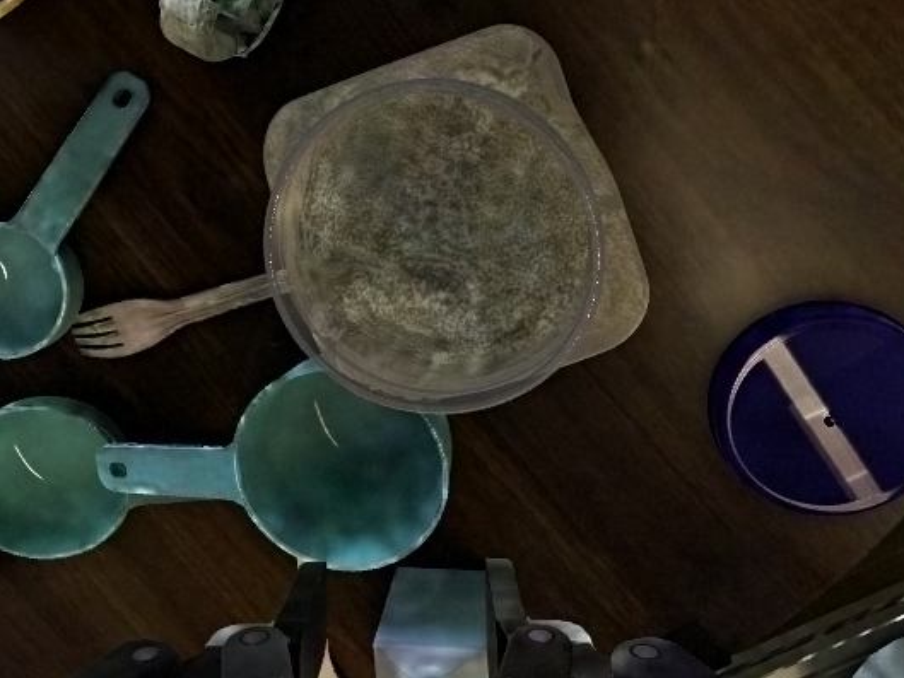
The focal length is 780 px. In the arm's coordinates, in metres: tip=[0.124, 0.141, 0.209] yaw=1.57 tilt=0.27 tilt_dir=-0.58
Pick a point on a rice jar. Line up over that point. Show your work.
Rice jar: at (421, 166)
Where the gripper would land: (477, 349)
Offset right in the image: about -0.005 m
Offset up in the image: about 0.100 m
Image right, in the arm's axes = (cos(yaw), sin(yaw)) = (cos(1.57), sin(1.57)) = (0.001, 1.000)
Image up, in the arm's axes = (-sin(yaw), cos(yaw)) = (-1.000, 0.001)
Move = offset right * image right + offset up * image up = -0.005 * (0.001, 1.000) + 0.100 * (-1.000, 0.001) = (-0.100, -0.005) m
Target = tip + move = (0.124, 0.141) + (-0.100, -0.005) = (0.024, 0.136) m
Distance to move = sqrt((-0.100)^2 + (-0.005)^2) = 0.100 m
Lined up already (within 0.02 m)? 0.100 >= 0.02, so no
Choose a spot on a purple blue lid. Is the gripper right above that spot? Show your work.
Purple blue lid: at (827, 438)
Where the gripper would land: (477, 349)
Offset right in the image: about 0.150 m
Offset up in the image: about -0.024 m
Image right, in the arm's axes = (cos(yaw), sin(yaw)) = (cos(1.57), sin(1.57)) = (0.001, 1.000)
Image up, in the arm's axes = (-sin(yaw), cos(yaw)) = (-1.000, 0.001)
Move = offset right * image right + offset up * image up = 0.150 * (0.001, 1.000) + (-0.024) * (-1.000, 0.001) = (0.024, 0.150) m
Target = tip + move = (0.124, 0.141) + (0.024, 0.150) = (0.148, 0.291) m
Distance to move = sqrt(0.024^2 + 0.150^2) = 0.152 m
Lined up (within 0.02 m)? 0.152 >= 0.02, so no
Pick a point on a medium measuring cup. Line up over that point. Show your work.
Medium measuring cup: at (46, 460)
Where the gripper would land: (477, 349)
Offset right in the image: about -0.218 m
Offset up in the image: about -0.068 m
Image right, in the arm's axes = (cos(yaw), sin(yaw)) = (cos(1.57), sin(1.57)) = (0.001, 1.000)
Image up, in the arm's axes = (-sin(yaw), cos(yaw)) = (-1.000, 0.001)
Move = offset right * image right + offset up * image up = -0.218 * (0.001, 1.000) + (-0.068) * (-1.000, 0.001) = (0.068, -0.218) m
Target = tip + move = (0.124, 0.141) + (0.068, -0.218) = (0.192, -0.077) m
Distance to move = sqrt(0.068^2 + (-0.218)^2) = 0.228 m
Lined up already (within 0.02 m)? 0.228 >= 0.02, so no
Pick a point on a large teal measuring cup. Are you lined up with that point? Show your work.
Large teal measuring cup: at (342, 502)
Where the gripper would land: (477, 349)
Offset right in the image: about -0.060 m
Offset up in the image: about -0.071 m
Image right, in the arm's axes = (cos(yaw), sin(yaw)) = (cos(1.57), sin(1.57)) = (0.001, 1.000)
Image up, in the arm's axes = (-sin(yaw), cos(yaw)) = (-1.000, 0.001)
Move = offset right * image right + offset up * image up = -0.060 * (0.001, 1.000) + (-0.071) * (-1.000, 0.001) = (0.071, -0.060) m
Target = tip + move = (0.124, 0.141) + (0.071, -0.060) = (0.195, 0.081) m
Distance to move = sqrt(0.071^2 + (-0.060)^2) = 0.093 m
Lined up (within 0.02 m)? 0.093 >= 0.02, so no
